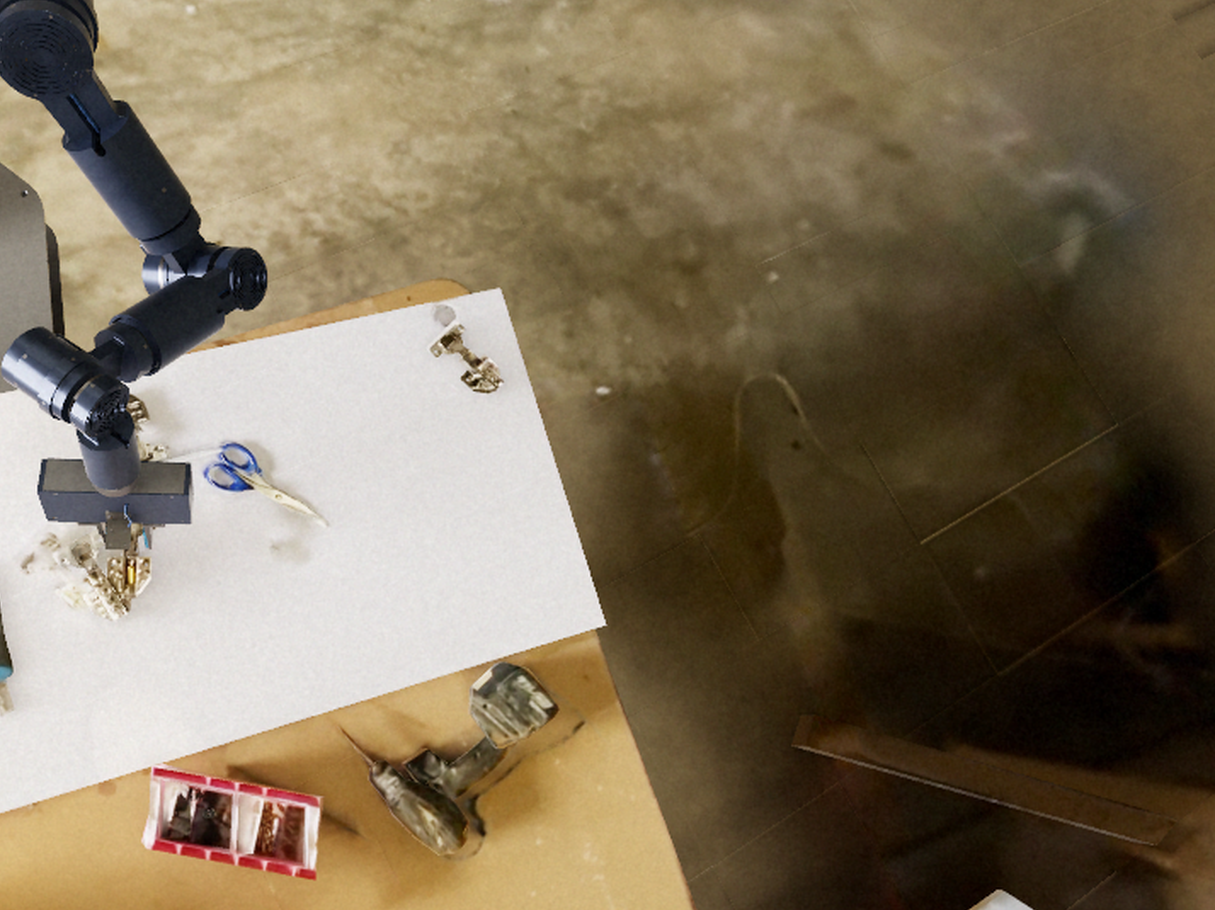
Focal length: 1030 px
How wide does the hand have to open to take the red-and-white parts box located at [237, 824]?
0.09 meters
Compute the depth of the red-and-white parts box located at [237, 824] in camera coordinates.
1.21 meters
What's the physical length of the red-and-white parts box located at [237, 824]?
0.20 meters
